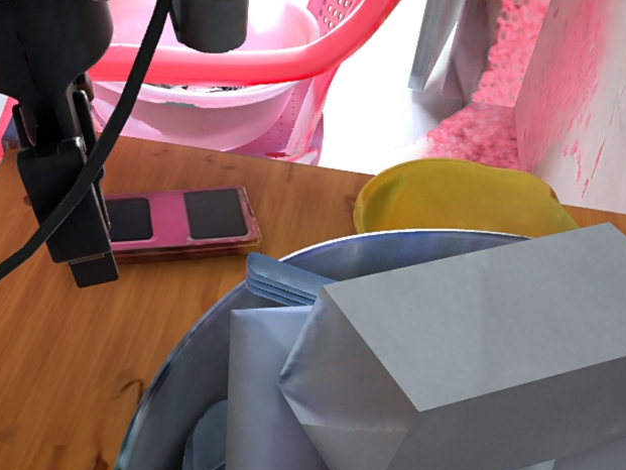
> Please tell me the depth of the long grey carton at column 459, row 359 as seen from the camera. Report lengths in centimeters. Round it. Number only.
30
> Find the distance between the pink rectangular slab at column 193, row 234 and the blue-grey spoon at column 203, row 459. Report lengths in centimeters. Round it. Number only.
31
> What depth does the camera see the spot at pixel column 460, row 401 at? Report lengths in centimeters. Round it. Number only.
28
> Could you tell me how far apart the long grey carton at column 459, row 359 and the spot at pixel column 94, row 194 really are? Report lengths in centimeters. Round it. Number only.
17
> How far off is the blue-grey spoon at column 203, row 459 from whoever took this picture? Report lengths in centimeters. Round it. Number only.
43
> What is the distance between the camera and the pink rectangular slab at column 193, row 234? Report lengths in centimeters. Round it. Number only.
71
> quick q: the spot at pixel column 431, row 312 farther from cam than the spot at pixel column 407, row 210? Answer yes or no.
No.
